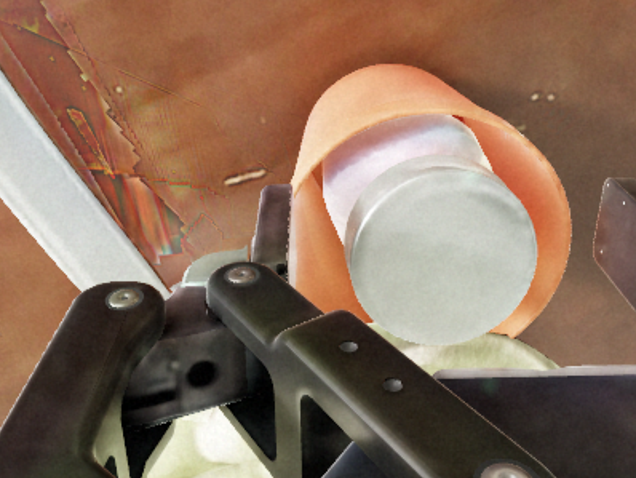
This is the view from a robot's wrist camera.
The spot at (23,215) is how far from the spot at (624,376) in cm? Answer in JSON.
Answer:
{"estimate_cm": 14.5}
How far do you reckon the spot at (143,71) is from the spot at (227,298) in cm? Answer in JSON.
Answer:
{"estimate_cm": 15.6}
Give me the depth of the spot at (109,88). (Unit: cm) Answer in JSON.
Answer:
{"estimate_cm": 24.5}
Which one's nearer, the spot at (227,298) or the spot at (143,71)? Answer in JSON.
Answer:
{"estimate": "spot at (227,298)"}
